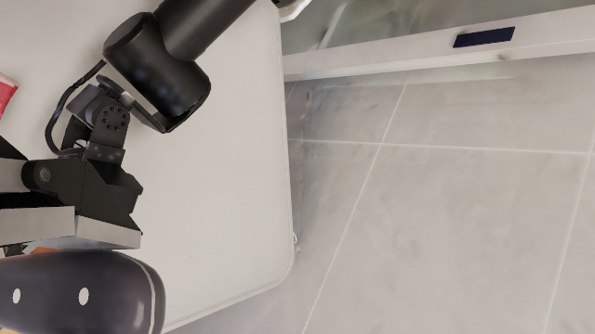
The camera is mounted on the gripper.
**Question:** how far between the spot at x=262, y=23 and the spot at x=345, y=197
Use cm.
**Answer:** 41.3cm

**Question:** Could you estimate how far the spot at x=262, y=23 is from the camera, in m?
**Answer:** 0.854m

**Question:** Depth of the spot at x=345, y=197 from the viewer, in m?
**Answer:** 1.003m

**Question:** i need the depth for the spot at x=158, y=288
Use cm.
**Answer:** 13.3cm

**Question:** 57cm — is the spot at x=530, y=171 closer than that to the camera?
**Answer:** no

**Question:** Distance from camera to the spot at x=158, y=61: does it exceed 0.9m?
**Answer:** no

